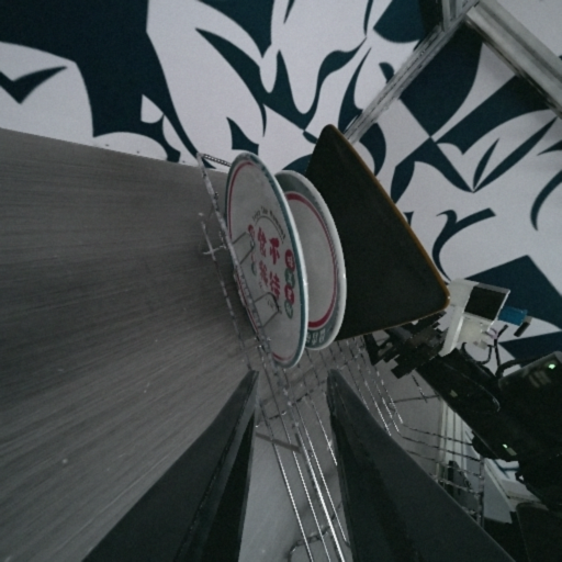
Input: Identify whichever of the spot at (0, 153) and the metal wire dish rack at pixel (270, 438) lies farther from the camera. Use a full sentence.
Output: Given the spot at (0, 153) and the metal wire dish rack at pixel (270, 438), the farther one from the lens is the spot at (0, 153).
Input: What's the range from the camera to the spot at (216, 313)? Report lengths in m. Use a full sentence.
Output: The picture puts the spot at (216, 313) at a depth of 0.255 m.
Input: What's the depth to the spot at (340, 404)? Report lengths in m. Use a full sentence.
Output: In this image, the depth of the spot at (340, 404) is roughly 0.068 m.
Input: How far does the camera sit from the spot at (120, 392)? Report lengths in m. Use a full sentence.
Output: As far as I can tell, the spot at (120, 392) is 0.169 m from the camera.
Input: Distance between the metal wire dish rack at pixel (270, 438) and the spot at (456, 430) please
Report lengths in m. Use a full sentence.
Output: The distance from the metal wire dish rack at pixel (270, 438) to the spot at (456, 430) is 0.583 m.
